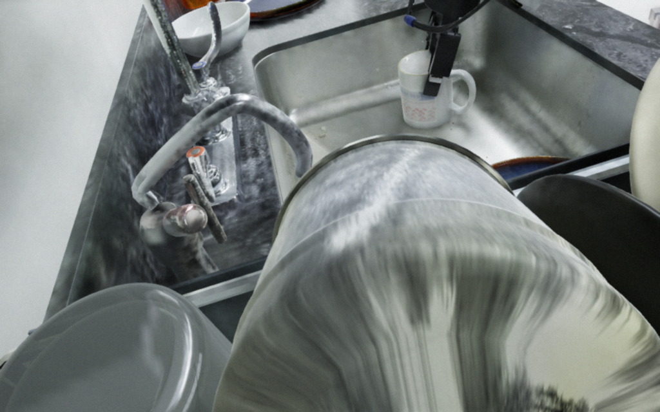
In the comparison between the faucet handle at x=196, y=153 and the white cup at x=418, y=106, the closer to the camera is the faucet handle.
The estimated depth of the surface at x=503, y=395 from the camera is 2.6 inches.
Checking the surface at x=203, y=187 against the surface at x=613, y=29, the farther from the camera turns out to be the surface at x=613, y=29.
The straight-line distance between the surface at x=304, y=255 and the faucet handle at x=196, y=153 is 14.9 inches.
